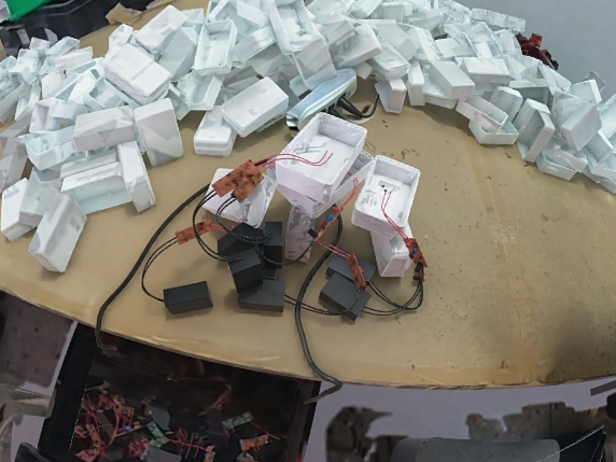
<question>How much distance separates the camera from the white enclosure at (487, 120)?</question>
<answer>Approximately 0.497 m.</answer>
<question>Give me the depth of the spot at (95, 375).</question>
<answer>Maybe 0.512 m.</answer>
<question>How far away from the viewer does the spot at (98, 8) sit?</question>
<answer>About 0.706 m from the camera.</answer>
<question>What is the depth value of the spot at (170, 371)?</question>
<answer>It's roughly 0.550 m from the lens.</answer>
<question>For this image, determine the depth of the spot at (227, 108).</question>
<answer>Looks like 0.434 m.</answer>
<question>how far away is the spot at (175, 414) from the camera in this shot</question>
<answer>That's 0.507 m.</answer>
